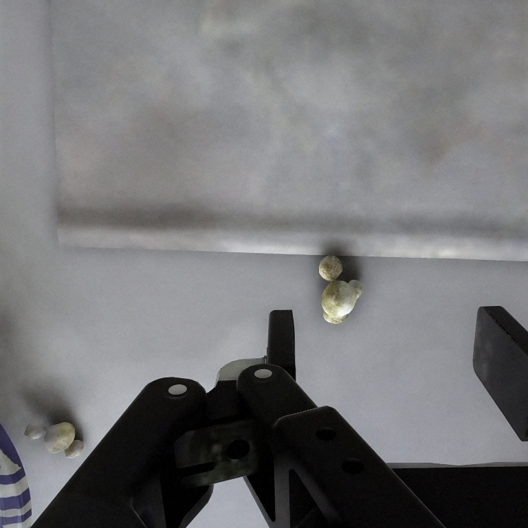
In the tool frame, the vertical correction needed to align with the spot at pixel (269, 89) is 2.8 inches up.
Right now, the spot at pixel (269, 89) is 3.5 inches from the gripper tips.
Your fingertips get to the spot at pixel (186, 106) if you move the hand 2.5 inches to the left, 2.5 inches up and 1.6 inches forward.
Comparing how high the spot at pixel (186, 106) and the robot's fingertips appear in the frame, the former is higher.
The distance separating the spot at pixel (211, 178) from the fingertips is 3.1 inches.
